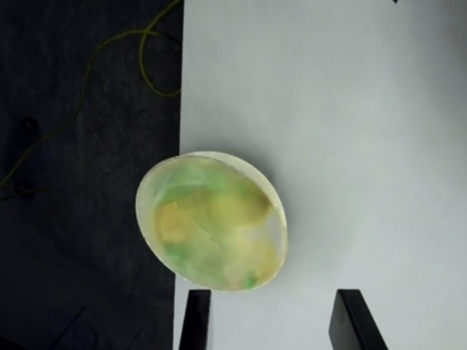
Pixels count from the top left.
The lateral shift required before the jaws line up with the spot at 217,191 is 2.3 cm left.
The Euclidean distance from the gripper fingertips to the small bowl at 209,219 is 10.1 cm.
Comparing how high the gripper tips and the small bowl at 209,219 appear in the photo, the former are lower.
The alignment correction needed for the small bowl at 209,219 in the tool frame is 2.9 cm left and 2.5 cm down.
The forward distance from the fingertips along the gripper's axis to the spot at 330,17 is 7.5 cm.
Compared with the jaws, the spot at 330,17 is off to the right.
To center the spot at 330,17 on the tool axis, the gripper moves 2.6 cm right and 8.4 cm up.
